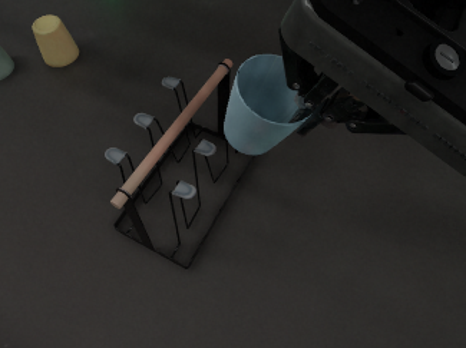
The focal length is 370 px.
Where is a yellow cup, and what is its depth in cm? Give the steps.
Pixel: (59, 45)
Edges: (39, 48), (70, 33)
Apparent span = √((70 - 39)² + (48 - 33)²) = 34 px
Real span ≈ 6.9 cm
Depth = focal length × real span / apparent span = 370 × 6.9 / 34 = 75.1 cm
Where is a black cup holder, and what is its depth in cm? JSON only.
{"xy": [152, 159], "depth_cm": 42.1}
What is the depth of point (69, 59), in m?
0.77
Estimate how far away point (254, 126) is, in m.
0.32
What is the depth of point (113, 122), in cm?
68.2
